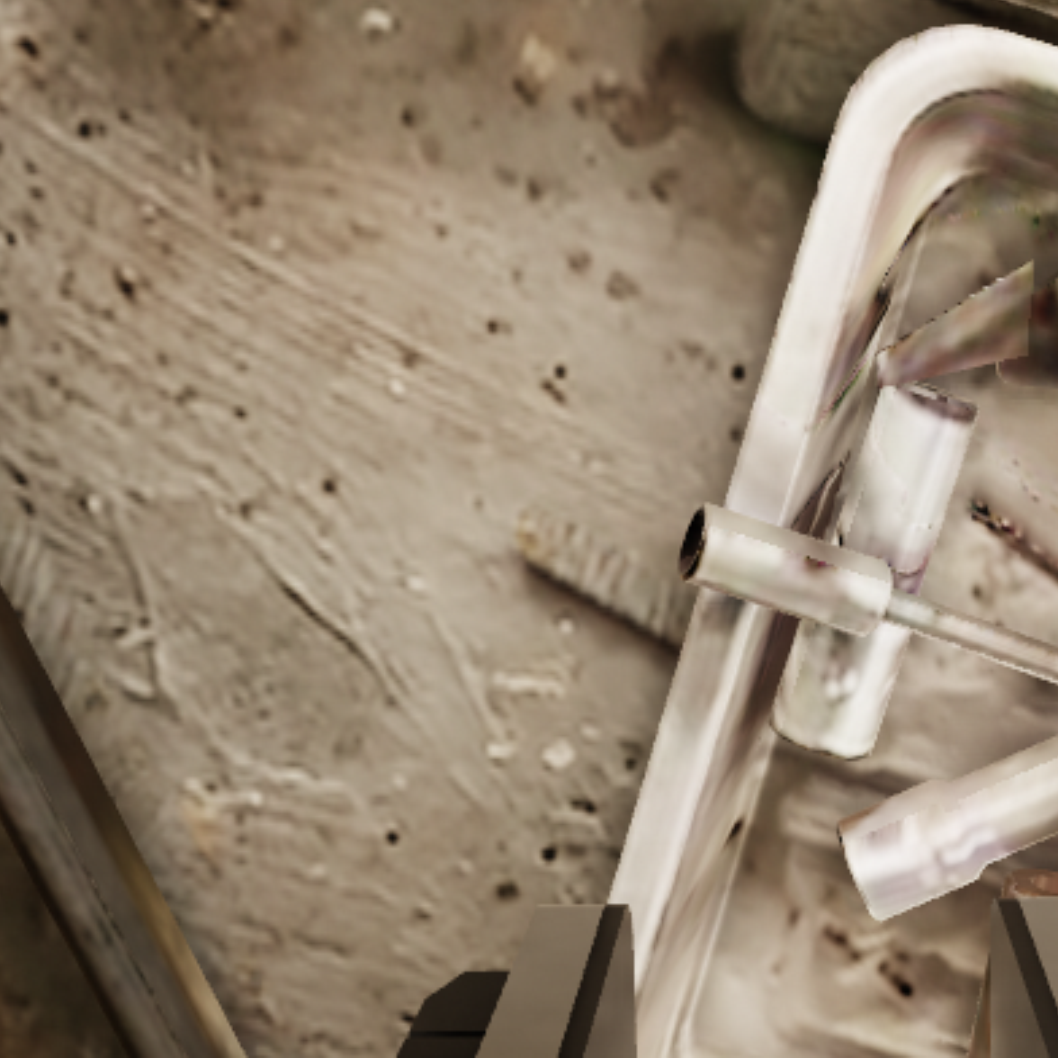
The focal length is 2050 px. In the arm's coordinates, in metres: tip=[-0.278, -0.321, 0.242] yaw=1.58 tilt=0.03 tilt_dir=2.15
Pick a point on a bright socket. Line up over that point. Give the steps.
Bright socket: at (897, 873)
Going straight down, the gripper lands at: (764, 457)
Gap right in the image ≈ 0.029 m
Gap up in the image ≈ -0.101 m
Image right, in the arm's axes = (cos(yaw), sin(yaw)) = (cos(1.58), sin(1.58)) = (-0.009, 1.000)
Image up, in the arm's axes = (-sin(yaw), cos(yaw)) = (-1.000, -0.009)
Move = gap right · image right + gap up · image up = 0.029 · (-0.009, 1.000) + (-0.101) · (-1.000, -0.009) = (0.101, 0.030) m
Target = tip + move = (-0.278, -0.321) + (0.101, 0.030) = (-0.177, -0.291) m
Length of the move = √(0.101² + 0.030²) = 0.105 m
Lined up to begin with (within 0.02 m)? 0.105 ≥ 0.02, so no
